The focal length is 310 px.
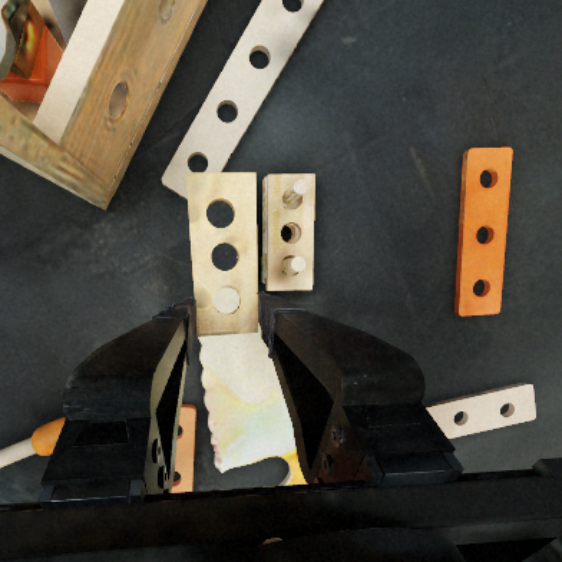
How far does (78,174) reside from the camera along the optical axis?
0.135 m

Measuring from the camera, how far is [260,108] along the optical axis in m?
0.211

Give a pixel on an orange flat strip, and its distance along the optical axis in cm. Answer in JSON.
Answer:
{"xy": [473, 264], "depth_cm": 24.6}

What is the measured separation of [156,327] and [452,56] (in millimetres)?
255

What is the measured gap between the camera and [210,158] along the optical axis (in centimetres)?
19.8

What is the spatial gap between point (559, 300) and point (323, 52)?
0.239 m

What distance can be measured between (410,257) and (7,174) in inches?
10.56

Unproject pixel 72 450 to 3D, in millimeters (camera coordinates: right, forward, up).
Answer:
(-43, 53, -35)

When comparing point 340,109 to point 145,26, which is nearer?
point 145,26

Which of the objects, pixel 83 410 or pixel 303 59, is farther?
pixel 303 59

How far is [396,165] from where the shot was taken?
0.235m

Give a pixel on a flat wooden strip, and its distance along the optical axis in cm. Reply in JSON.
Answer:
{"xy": [210, 134], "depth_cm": 19.8}

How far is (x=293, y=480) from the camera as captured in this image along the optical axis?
0.217m

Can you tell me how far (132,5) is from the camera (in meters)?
0.130

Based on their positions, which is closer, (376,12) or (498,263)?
(376,12)

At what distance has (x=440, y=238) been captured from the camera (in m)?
0.245

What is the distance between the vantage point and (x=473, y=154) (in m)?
0.242

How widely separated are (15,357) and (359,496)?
22.5cm

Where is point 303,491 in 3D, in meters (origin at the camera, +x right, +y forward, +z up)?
(0.003, 0.060, -0.043)
